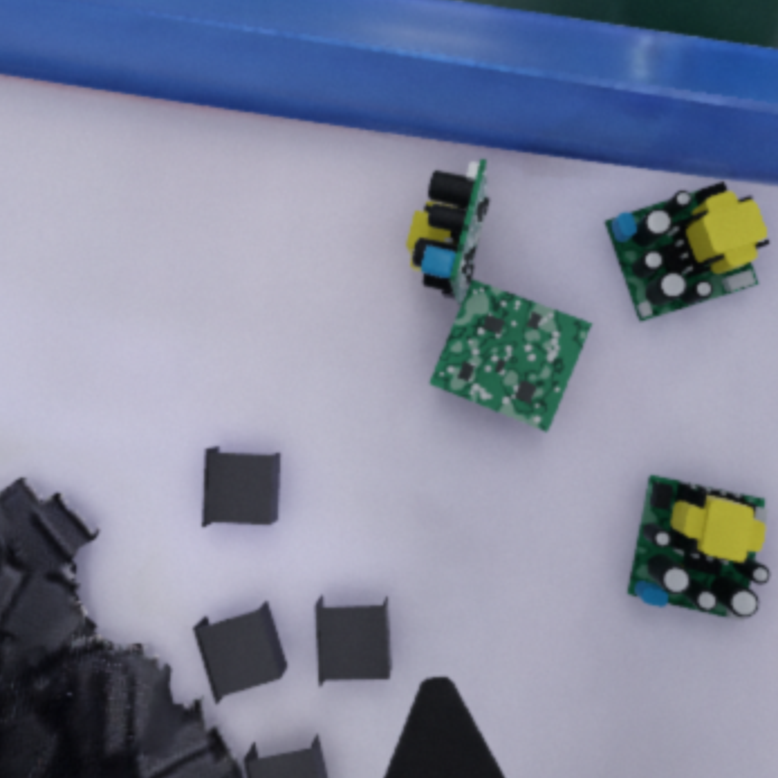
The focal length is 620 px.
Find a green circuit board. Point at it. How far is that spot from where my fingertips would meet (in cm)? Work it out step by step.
Where the fingertips would meet: at (438, 709), depth ≈ 10.0 cm
Green circuit board: at (514, 380), depth ≈ 17.0 cm
Forward = object depth - fingertip depth = 17.0 - 10.0 = 7.0 cm
Right of the fingertips ≈ 2.6 cm
Down from the fingertips ≈ -5.2 cm
Straight-line distance = √(forward² + right² + down²) = √(7.0² + 2.6² + (-5.2)²) = 9.1 cm
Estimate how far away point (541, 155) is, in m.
0.191
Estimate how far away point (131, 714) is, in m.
0.185
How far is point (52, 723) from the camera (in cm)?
17.1
